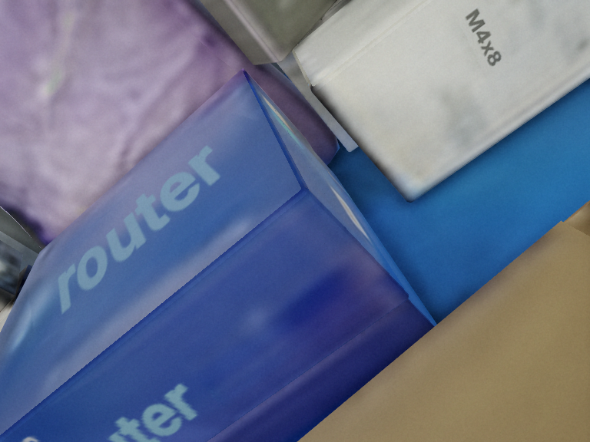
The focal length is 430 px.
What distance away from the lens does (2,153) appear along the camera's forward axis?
276mm

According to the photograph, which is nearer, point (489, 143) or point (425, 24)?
point (425, 24)

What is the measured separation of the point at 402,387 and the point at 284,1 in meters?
0.218

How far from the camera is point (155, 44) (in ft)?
0.897

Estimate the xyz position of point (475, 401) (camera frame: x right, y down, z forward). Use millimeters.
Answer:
(44, 45, 106)

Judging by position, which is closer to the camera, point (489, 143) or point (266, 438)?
point (266, 438)

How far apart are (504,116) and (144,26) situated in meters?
0.218

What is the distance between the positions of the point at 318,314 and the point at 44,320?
134mm

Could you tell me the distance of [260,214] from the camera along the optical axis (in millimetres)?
131

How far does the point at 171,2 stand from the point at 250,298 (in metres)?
0.222

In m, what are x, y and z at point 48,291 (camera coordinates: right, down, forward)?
(-0.128, 0.037, 0.225)

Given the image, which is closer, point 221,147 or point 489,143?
point 221,147

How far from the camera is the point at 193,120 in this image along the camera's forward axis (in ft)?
0.843

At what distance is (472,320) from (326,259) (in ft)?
0.151

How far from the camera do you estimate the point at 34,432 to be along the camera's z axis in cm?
15.3

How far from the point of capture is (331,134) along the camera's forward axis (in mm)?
325

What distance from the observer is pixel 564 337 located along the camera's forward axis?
0.103m

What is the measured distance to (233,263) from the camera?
13.1cm

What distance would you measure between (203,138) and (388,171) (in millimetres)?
99

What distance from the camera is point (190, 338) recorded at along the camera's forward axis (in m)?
0.144

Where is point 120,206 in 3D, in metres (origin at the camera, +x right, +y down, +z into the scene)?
(-0.096, -0.008, 0.239)

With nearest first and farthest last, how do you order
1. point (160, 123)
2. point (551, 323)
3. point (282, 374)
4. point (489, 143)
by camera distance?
point (551, 323)
point (282, 374)
point (489, 143)
point (160, 123)

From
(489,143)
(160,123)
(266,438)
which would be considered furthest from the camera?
(160,123)
